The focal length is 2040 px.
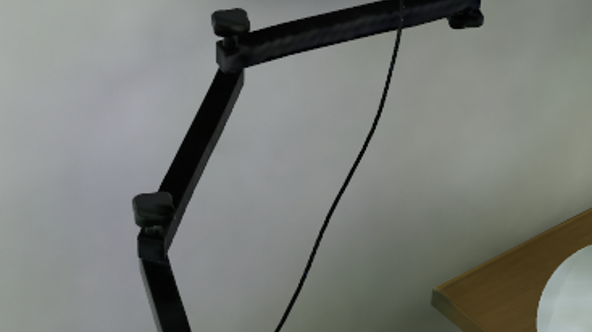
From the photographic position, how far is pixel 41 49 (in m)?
1.761

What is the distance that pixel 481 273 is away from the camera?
2.341 m

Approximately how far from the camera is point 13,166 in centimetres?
181.2

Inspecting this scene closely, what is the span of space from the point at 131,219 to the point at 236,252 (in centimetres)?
16.1

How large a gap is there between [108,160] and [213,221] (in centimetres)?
17.6

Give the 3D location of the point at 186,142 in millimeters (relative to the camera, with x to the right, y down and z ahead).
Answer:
(-90, -19, 1678)

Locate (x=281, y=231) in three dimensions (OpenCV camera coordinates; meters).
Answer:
(-0.015, 0.067, 2.098)

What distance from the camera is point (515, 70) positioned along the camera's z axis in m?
2.210

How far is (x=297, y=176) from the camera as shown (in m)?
2.069

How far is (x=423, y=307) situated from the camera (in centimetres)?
233.5

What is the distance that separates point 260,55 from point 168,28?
12.4 cm

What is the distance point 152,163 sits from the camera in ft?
6.310

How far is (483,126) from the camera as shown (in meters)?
2.226

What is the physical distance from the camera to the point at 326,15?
70.48 inches

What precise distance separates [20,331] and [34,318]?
18 millimetres

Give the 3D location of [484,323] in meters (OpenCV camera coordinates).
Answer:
(0.211, 0.176, 2.273)
